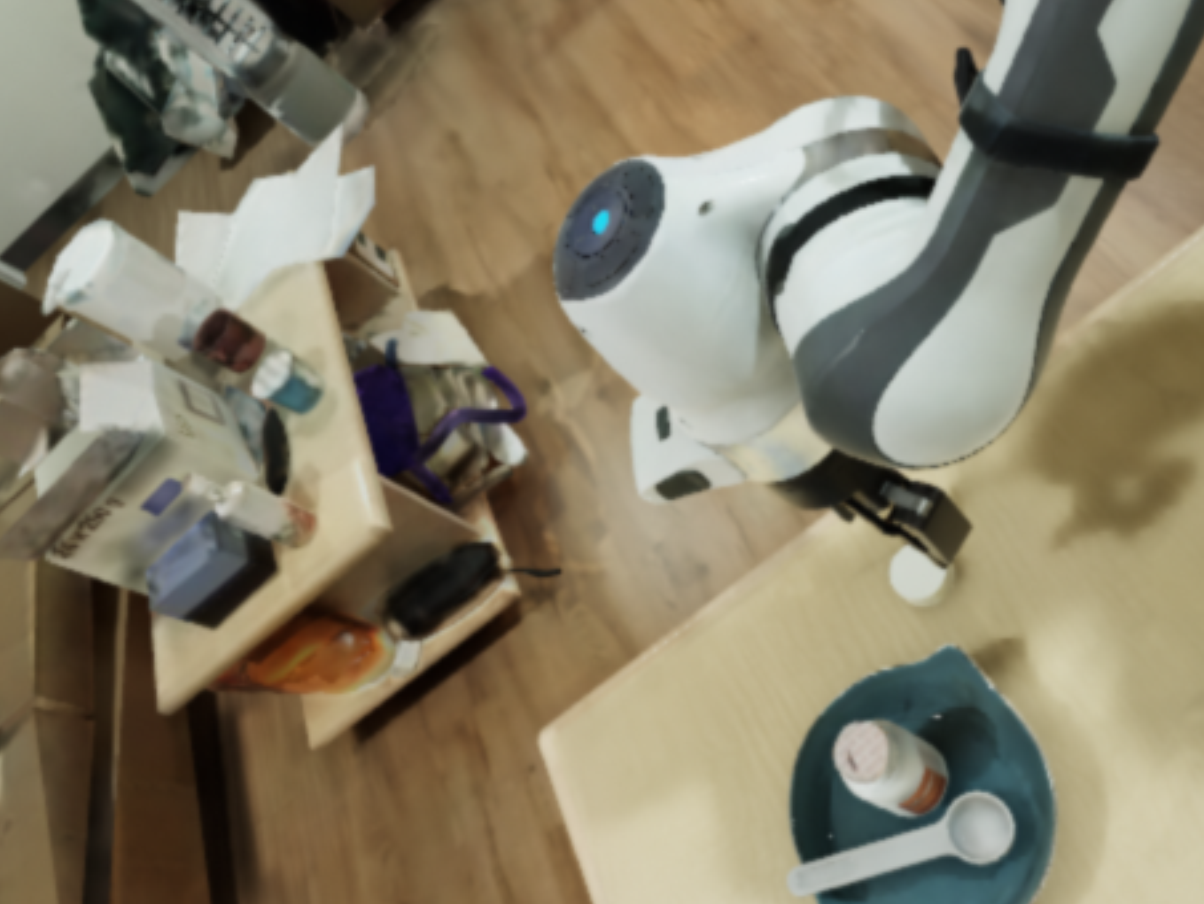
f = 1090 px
* **the white pill bottle at pixel (886, 780) depth from viewpoint:** 66.2cm
* **the measuring spoon depth value:** 69.1cm
* **the white pill bottle at pixel (886, 780) physical width:** 4.9cm
